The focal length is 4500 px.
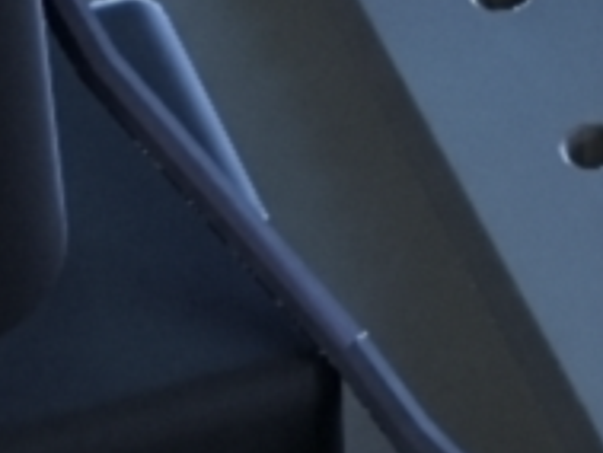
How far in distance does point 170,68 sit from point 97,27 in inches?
1.17

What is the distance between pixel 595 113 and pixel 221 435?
5.4 centimetres

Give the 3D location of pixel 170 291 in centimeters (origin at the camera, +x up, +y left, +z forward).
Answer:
(-0.6, 1.2, 42.1)

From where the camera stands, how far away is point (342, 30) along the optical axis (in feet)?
1.52

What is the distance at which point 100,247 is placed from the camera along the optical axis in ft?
1.40

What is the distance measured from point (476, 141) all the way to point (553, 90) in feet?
0.04

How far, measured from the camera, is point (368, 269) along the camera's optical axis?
1.481 ft

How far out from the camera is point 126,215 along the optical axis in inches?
16.87

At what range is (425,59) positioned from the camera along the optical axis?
447 mm

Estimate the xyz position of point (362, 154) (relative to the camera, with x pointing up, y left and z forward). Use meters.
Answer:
(0.007, -0.006, 0.464)

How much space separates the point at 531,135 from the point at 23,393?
59 mm

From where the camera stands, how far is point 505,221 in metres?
0.43

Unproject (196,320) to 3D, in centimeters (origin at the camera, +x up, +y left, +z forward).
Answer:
(-0.9, 1.0, 41.8)

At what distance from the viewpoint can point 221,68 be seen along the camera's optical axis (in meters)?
0.47

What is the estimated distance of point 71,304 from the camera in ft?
1.38

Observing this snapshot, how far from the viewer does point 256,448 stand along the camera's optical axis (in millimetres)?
416
